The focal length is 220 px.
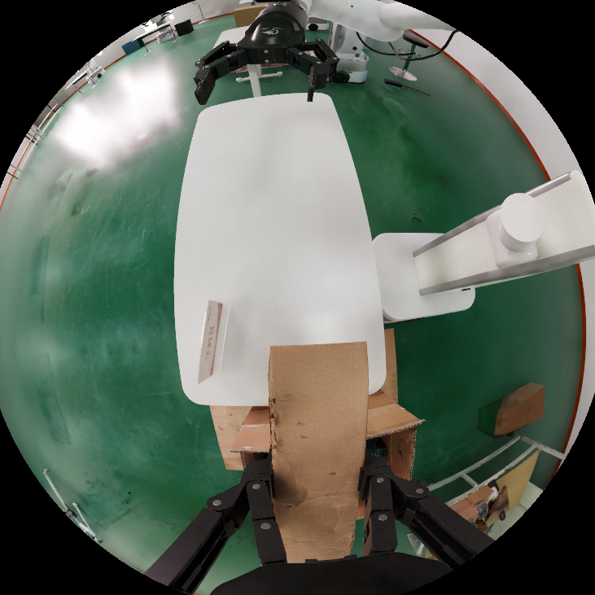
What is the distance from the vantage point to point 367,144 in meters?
1.42

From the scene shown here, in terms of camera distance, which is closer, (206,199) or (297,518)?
(297,518)

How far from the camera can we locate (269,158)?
61.8 cm

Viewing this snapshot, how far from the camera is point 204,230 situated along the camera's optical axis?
0.59 m

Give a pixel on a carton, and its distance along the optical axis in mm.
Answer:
[492, 424], 988 mm

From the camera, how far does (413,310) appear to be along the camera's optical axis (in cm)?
89.4

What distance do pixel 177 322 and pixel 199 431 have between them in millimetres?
1124

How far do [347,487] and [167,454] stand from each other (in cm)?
189.1

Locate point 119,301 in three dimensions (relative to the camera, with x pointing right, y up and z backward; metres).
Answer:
(-1.401, -0.030, -1.301)

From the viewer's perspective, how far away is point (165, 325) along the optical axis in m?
1.28

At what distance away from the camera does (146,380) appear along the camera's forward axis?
1.24 meters

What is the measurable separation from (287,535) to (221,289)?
1.850ft

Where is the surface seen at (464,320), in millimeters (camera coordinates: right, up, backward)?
(1231, -166, -1264)

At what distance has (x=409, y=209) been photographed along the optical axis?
1.35 metres

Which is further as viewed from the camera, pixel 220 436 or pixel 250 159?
pixel 220 436

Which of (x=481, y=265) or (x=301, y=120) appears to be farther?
(x=301, y=120)

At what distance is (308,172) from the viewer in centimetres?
60.9

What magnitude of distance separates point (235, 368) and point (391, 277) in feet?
2.46
